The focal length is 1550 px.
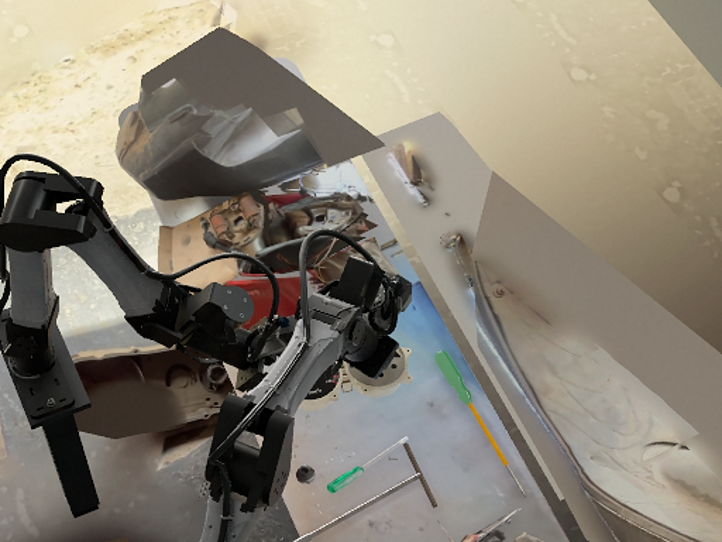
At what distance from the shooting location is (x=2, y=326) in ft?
7.890

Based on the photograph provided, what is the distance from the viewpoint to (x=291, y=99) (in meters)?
2.545

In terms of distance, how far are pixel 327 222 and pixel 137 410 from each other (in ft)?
1.943

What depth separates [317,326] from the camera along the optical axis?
2.043m

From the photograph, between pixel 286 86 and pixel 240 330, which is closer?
pixel 240 330

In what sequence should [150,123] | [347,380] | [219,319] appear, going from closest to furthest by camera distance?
[219,319]
[347,380]
[150,123]

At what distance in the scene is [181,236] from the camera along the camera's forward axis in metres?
2.505

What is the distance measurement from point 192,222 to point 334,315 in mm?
530

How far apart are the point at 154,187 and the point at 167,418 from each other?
1.730 ft

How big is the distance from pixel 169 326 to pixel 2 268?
245 mm

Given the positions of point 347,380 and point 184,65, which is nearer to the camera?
point 347,380

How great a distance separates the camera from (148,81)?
253.5cm

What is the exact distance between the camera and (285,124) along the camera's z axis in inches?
99.38

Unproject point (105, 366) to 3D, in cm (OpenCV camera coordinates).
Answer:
(-45.7, 17.0, 276.6)

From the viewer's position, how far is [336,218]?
243.3 cm

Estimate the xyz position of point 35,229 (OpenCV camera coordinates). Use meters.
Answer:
(-0.425, -0.054, 2.024)

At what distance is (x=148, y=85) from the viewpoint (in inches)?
99.65

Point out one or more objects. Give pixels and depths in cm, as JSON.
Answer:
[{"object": "yellow shafted screwdriver", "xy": [454, 380], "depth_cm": 234.5}, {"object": "metal engine component", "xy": [343, 206], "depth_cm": 245.5}, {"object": "small green handled screwdriver", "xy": [332, 486], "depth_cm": 224.0}]
